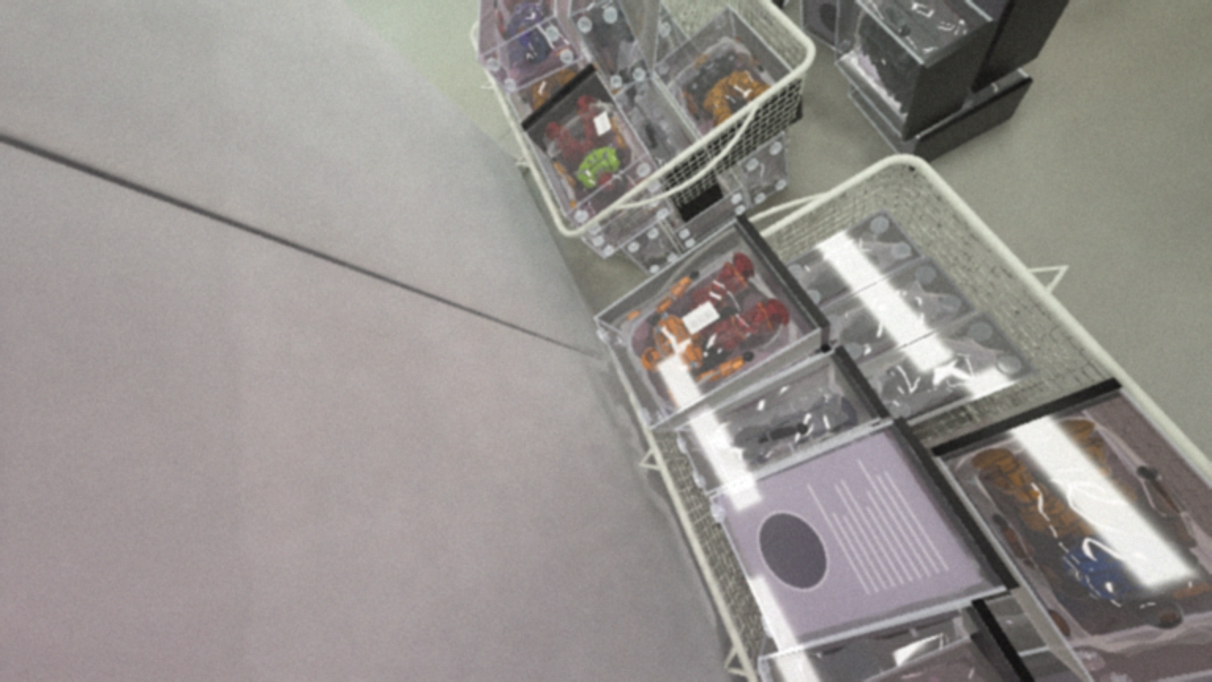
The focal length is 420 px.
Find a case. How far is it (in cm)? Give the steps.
Location: (783, 414)
Opposite edges: (692, 467), (866, 380)
Size in the image = √((866 − 692)² + (467 − 380)²) = 195 px
Physical size ≈ 11.5 cm
Distance = focal length × physical size ÷ size in the image = 420 × 11.5 ÷ 195 = 24.8 cm
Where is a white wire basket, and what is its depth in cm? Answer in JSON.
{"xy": [774, 90], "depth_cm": 31.9}
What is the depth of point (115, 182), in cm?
11.4
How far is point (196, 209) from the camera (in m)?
0.128
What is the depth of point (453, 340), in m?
0.201
